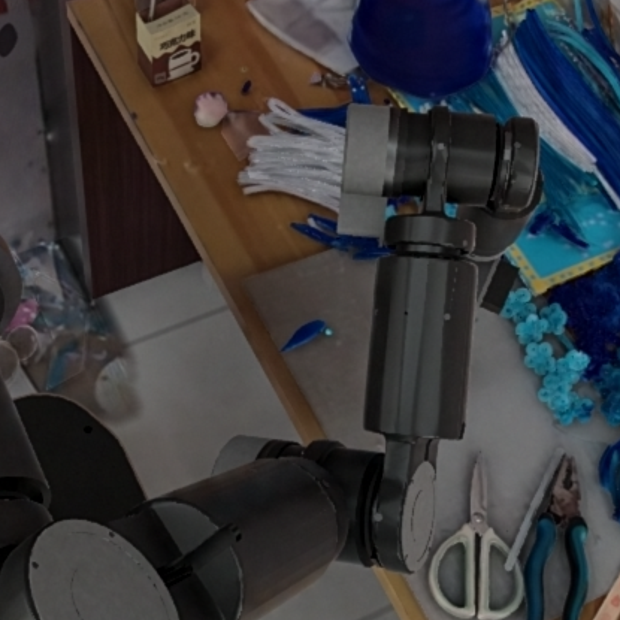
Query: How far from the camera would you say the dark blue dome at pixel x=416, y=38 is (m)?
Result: 1.287
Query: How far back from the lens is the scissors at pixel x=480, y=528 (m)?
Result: 1.110
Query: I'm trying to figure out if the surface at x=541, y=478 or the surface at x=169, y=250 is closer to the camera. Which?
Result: surface at x=541, y=478
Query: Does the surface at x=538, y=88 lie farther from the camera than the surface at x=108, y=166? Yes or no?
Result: No
